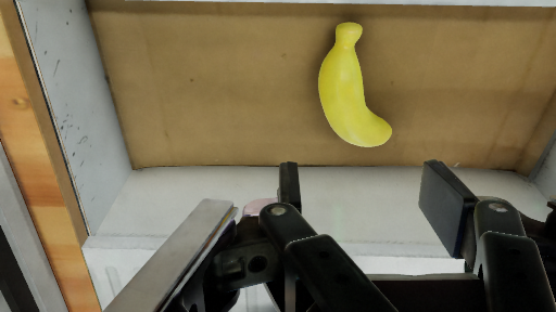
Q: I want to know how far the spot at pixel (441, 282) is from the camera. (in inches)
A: The camera is 3.8 in from the spot at pixel (441, 282).
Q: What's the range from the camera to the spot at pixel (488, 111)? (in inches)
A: About 12.1 in from the camera.
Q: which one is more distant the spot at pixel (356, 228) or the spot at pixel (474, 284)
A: Looks like the spot at pixel (356, 228).
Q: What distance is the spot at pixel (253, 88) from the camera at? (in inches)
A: I'd say 11.7 in.
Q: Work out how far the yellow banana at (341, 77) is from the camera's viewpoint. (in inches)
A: 10.1 in or so.
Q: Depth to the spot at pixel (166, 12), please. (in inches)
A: Approximately 10.3 in.
